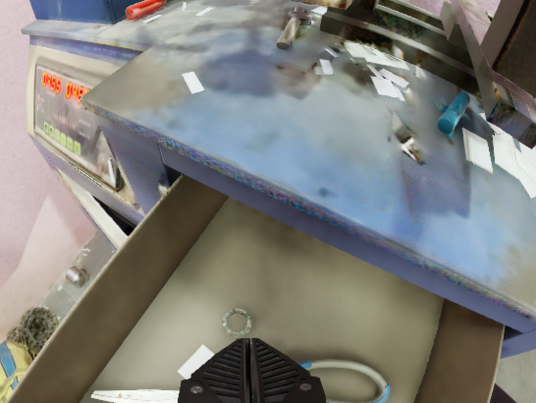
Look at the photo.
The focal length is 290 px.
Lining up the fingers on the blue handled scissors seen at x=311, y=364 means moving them 0.043 m right and 0.018 m down.
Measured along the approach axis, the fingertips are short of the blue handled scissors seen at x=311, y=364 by 0.014 m.
